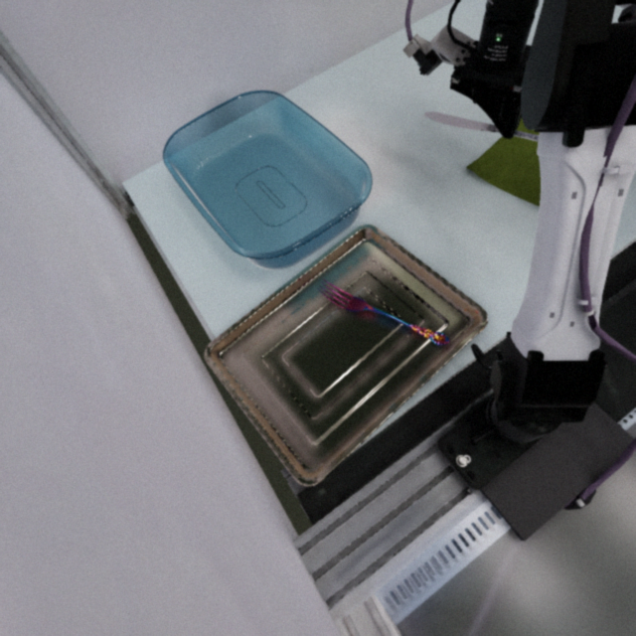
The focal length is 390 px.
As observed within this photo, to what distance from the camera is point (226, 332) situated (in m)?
0.59

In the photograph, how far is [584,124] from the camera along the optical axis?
0.28m

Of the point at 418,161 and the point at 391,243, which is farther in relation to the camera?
the point at 418,161

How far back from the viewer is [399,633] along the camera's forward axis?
41.7 cm

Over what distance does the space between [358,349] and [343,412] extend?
0.10 m

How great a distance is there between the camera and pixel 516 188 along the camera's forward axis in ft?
2.18

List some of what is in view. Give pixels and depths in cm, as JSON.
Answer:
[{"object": "purple blue metal fork", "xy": [354, 305], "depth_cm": 59.9}, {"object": "silver knife", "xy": [447, 118], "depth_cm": 61.6}, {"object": "silver metal tray", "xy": [361, 370], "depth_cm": 55.4}, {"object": "clear blue basin", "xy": [218, 156], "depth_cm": 80.4}]

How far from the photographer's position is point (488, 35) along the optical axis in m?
0.47

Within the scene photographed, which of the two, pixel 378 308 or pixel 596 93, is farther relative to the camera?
pixel 378 308

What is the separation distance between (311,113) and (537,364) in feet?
2.32

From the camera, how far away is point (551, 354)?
359mm

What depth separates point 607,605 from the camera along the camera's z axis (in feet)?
1.33

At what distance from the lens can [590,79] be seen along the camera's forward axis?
10.38 inches

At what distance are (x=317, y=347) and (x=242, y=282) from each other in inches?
7.06

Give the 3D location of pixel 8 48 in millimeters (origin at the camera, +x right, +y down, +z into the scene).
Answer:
(-424, -370, 532)

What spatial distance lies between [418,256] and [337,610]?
48.9 cm

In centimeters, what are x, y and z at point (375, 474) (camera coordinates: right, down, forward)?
(7.5, 20.4, 50.8)

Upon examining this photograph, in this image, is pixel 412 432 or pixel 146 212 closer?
pixel 412 432
